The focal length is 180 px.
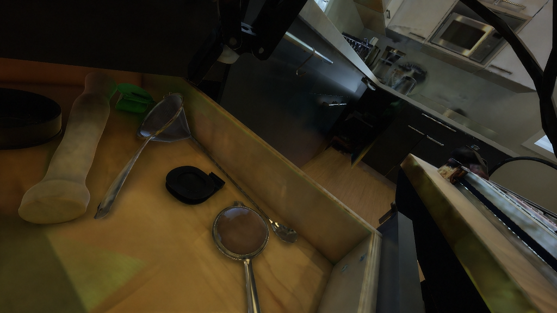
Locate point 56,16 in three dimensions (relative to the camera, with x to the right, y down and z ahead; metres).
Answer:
(-0.189, -0.119, 0.155)

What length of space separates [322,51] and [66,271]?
65.2cm

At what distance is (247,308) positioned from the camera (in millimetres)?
181

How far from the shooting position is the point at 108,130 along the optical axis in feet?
0.928

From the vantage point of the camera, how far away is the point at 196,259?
196 millimetres

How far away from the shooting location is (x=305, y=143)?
1.116 metres

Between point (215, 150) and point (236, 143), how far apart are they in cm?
5.9

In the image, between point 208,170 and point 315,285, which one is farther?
point 208,170

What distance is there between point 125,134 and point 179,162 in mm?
97

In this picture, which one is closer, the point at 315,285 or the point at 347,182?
the point at 315,285

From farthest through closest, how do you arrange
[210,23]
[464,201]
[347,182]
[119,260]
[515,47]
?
[347,182], [464,201], [210,23], [119,260], [515,47]

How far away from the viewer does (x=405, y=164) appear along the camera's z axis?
422 mm

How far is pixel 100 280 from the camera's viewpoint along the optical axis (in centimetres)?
15.4

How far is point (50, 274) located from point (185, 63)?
26.1cm

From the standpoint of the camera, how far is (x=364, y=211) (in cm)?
156.9

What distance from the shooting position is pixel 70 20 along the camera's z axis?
0.532ft

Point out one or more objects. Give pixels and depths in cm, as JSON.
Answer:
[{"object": "black round lid", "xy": [181, 183], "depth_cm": 25.0}, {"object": "small mesh strainer", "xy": [230, 229], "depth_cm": 21.9}, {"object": "conical strainer", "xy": [173, 124], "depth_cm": 29.2}, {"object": "wooden muddler", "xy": [68, 195], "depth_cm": 16.0}]

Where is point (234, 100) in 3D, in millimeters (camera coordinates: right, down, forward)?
(-92, -118, 386)
